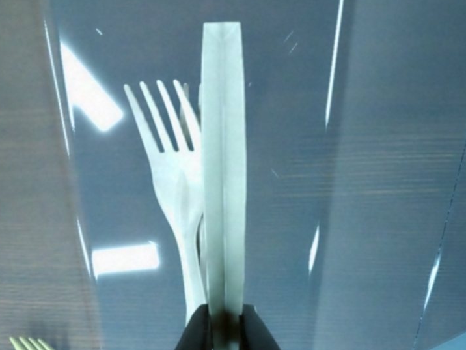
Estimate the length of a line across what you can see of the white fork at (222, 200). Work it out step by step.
Real size ≈ 1.0 cm
Endpoints: (202, 200), (245, 200)
Apparent size = 245 - 202 = 43 px
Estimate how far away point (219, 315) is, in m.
0.08
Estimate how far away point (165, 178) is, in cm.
12.5
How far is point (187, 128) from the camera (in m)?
0.11
